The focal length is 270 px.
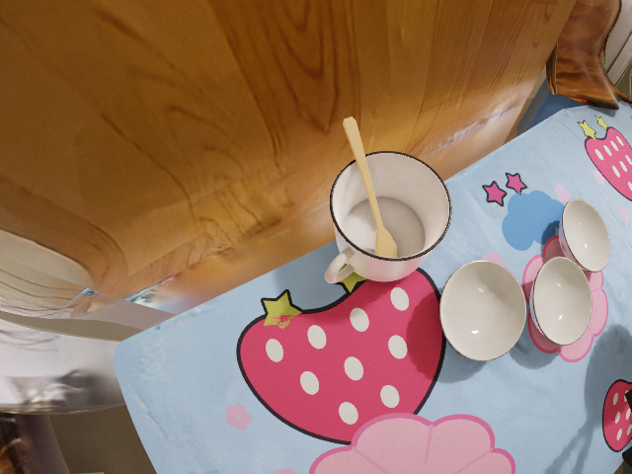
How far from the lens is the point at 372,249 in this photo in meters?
0.264

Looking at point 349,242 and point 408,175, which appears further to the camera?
point 408,175

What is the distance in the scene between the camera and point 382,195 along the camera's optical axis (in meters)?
0.280

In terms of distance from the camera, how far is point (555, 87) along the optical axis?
0.314 m

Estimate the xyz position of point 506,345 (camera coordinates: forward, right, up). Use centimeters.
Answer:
(19.0, 16.9, -9.6)

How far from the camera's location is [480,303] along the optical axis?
229 millimetres

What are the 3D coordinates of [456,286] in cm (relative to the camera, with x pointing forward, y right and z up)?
(23.1, 13.1, -4.6)

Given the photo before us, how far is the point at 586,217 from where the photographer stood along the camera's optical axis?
22.4 cm

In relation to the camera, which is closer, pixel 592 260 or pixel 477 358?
pixel 477 358

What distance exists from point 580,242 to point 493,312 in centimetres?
16.8

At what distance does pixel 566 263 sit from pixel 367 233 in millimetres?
223

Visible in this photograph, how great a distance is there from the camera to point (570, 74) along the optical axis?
0.984 feet

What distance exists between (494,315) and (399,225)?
0.438 feet

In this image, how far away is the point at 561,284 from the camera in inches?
8.38

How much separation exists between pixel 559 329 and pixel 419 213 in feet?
0.670

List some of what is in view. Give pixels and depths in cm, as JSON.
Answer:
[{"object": "white bowl", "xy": [496, 317], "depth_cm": 21.8}, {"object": "tan spoon", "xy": [390, 249], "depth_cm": 24.6}]

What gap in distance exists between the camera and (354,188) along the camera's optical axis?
0.251m

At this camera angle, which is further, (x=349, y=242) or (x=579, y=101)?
(x=579, y=101)
